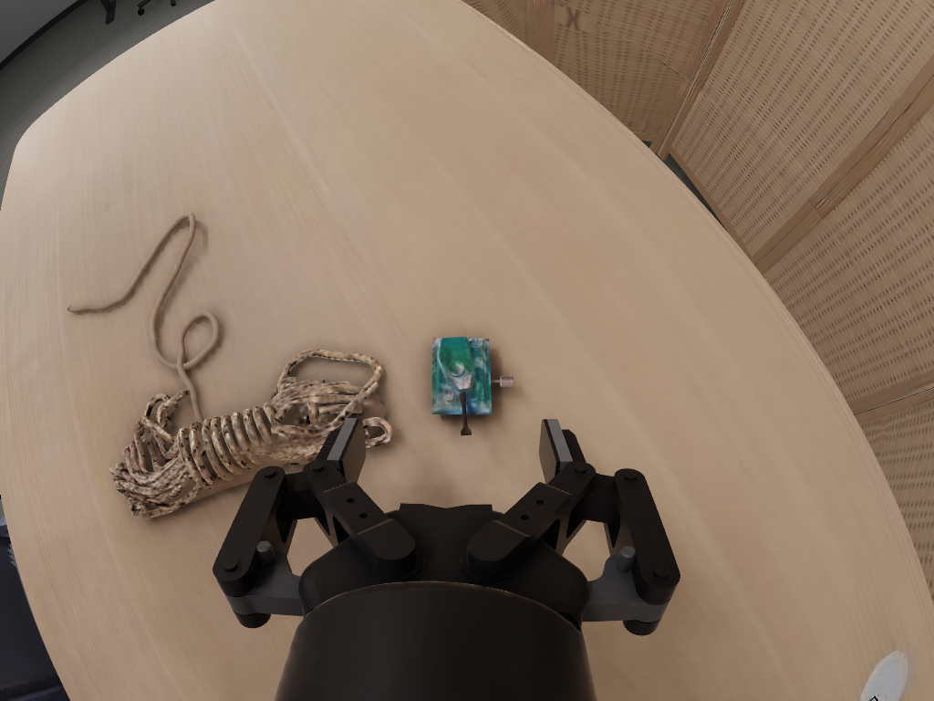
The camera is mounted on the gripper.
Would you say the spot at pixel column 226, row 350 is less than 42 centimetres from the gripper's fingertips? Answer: Yes
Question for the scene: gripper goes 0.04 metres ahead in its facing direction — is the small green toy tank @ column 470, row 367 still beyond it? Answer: Yes
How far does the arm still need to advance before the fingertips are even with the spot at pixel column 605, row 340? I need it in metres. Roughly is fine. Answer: 0.09
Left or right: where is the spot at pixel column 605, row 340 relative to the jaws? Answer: right
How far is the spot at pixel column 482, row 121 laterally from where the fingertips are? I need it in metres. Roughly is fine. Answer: 0.02 to the right
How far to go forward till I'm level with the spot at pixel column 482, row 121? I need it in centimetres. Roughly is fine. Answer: 22
